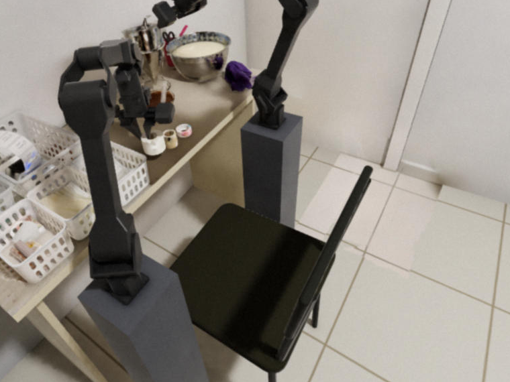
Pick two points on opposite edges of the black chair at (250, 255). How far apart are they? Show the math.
Physical size ≈ 39.6 cm
Edge pixels: (199, 231), (322, 289)
Size in pixels = √((322 - 199)² + (289 - 231)²) = 136 px
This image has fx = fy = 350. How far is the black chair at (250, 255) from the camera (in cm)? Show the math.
Distance = focal length · physical size / size in pixels = 350 · 39.6 / 136 = 101.9 cm
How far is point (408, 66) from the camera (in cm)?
157.4
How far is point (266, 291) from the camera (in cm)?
95.1
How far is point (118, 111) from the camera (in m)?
0.898
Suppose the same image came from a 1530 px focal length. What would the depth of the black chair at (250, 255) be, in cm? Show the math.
Distance = focal length · physical size / size in pixels = 1530 · 39.6 / 136 = 445.5 cm
